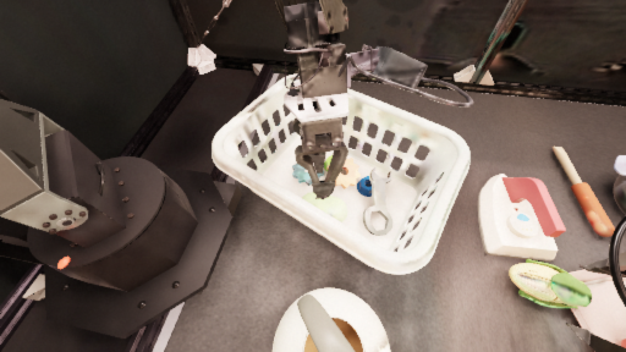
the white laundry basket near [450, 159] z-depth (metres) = 0.31
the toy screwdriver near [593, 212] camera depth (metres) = 0.35
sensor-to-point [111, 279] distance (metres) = 0.24
